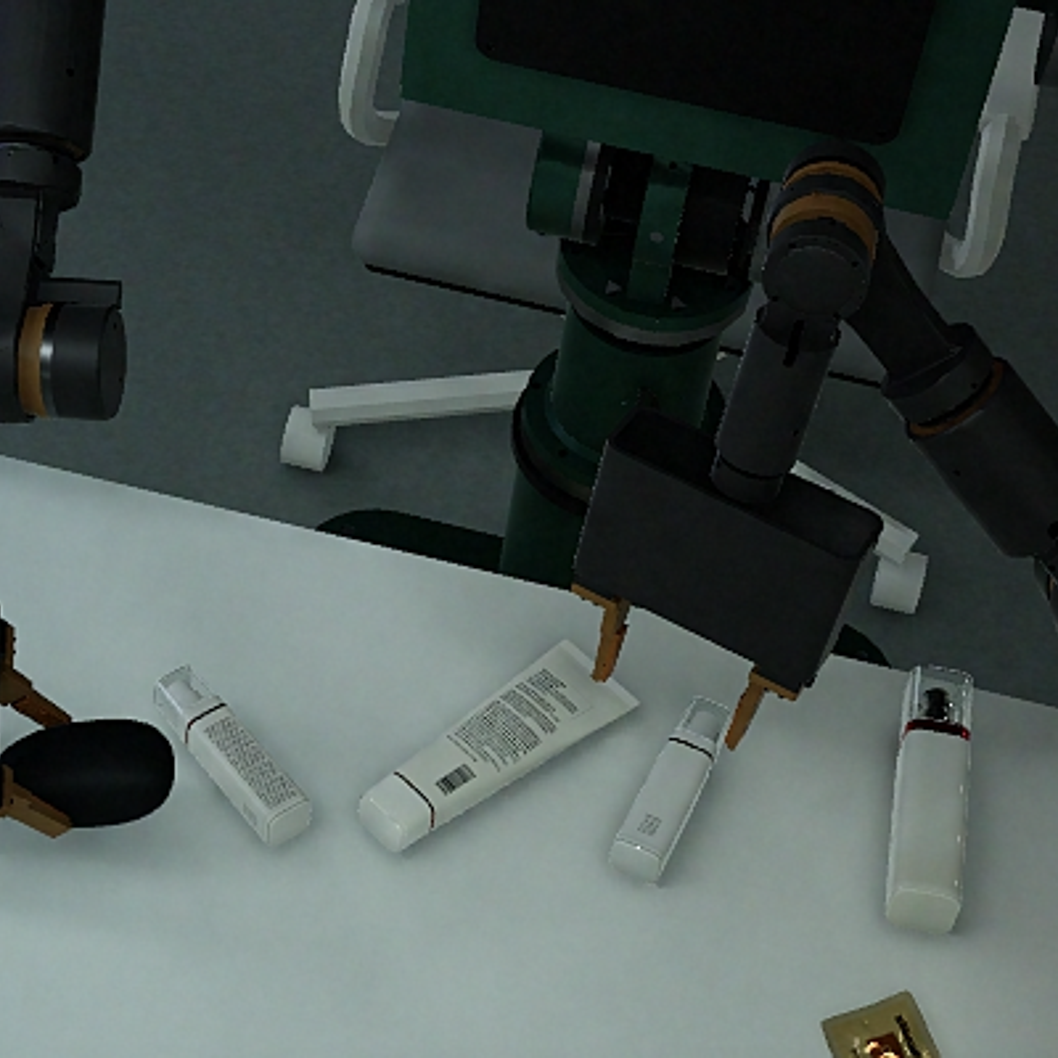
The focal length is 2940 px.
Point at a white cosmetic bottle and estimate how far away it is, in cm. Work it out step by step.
Position in the image: (215, 731)
Edge pixels: (191, 706), (297, 833)
Size in pixels = sqrt((297 - 191)^2 + (833 - 706)^2) = 165 px
Actual size: about 9.5 cm
Distance from the camera = focal length * actual size / size in pixels = 2940 * 9.5 / 165 = 169.3 cm
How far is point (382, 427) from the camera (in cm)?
286.8
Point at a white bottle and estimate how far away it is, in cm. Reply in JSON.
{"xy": [691, 763], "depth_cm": 166.8}
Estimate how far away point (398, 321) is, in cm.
296.2
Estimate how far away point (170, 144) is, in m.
3.116
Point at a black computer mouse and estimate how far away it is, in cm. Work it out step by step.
Position in the image: (62, 760)
Edge pixels: (85, 719), (85, 827)
Size in pixels = 827 - 719 = 108 px
Actual size: about 5.9 cm
Distance from the camera = focal length * actual size / size in pixels = 2940 * 5.9 / 108 = 160.6 cm
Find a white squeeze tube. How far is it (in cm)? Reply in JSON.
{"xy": [490, 747], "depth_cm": 167.0}
